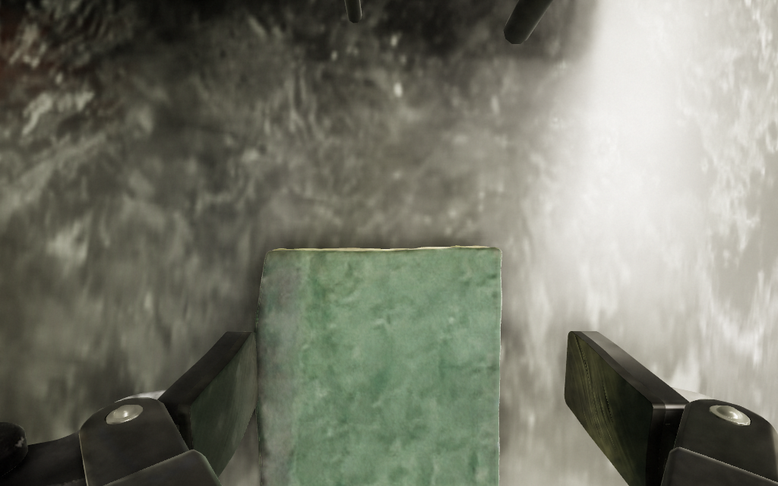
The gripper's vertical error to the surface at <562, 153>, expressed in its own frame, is 6 cm up.
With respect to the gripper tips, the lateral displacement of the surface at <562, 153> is 5 cm to the right.
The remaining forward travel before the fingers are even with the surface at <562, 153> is 2 cm.
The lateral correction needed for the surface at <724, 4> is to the right.
